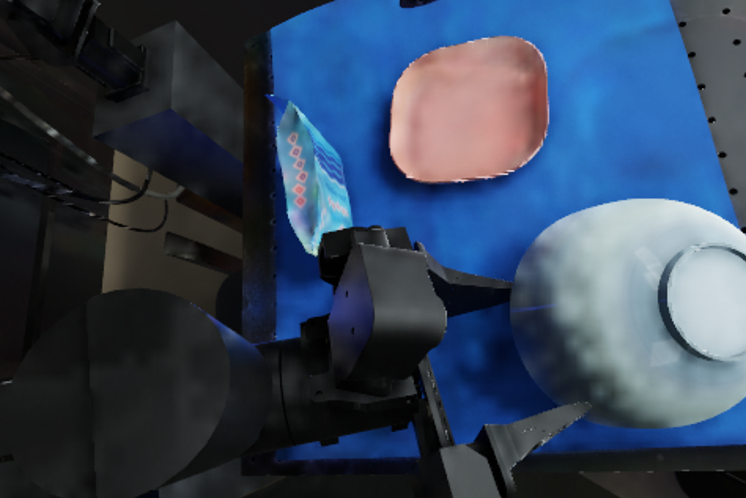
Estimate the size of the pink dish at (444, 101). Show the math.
Physical size ≈ 13.6 cm
Opposite edges: (392, 113), (548, 106)
Apparent size = √((548 - 392)² + (113 - 106)²) = 156 px
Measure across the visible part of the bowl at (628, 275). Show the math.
Physical size ≈ 12.5 cm
Opposite edges: (646, 198), (646, 428)
Apparent size = 428 - 198 = 230 px
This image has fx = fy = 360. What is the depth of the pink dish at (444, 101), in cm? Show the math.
Distance from the camera = focal length × physical size / apparent size = 360 × 13.6 / 156 = 31.4 cm
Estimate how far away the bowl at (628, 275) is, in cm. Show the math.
Distance from the camera = focal length × physical size / apparent size = 360 × 12.5 / 230 = 19.6 cm
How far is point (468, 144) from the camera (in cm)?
32.8
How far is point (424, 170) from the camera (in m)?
0.334
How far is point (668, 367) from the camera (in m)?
0.175
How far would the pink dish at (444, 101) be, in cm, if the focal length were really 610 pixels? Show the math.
Distance from the camera = focal length × physical size / apparent size = 610 × 13.6 / 156 = 53.2 cm
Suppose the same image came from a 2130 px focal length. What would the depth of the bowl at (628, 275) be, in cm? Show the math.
Distance from the camera = focal length × physical size / apparent size = 2130 × 12.5 / 230 = 115.8 cm
